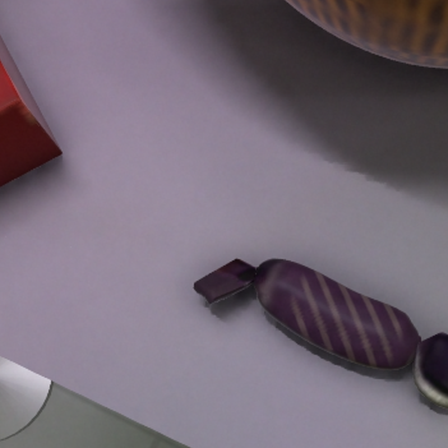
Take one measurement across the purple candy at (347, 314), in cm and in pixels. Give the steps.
True span ≈ 1.9 cm
Opposite edges: (330, 353), (357, 292)
Span in pixels = √((357 - 330)² + (353 - 292)²) = 67 px
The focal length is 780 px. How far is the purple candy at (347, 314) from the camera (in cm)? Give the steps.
Distance from the camera = focal length × true span / span in pixels = 780 × 1.9 / 67 = 22.1 cm
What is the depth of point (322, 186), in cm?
24.4
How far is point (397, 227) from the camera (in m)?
0.238
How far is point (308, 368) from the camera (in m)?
0.226
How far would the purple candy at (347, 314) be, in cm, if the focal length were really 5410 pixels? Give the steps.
Distance from the camera = focal length × true span / span in pixels = 5410 × 1.9 / 67 = 153.4 cm
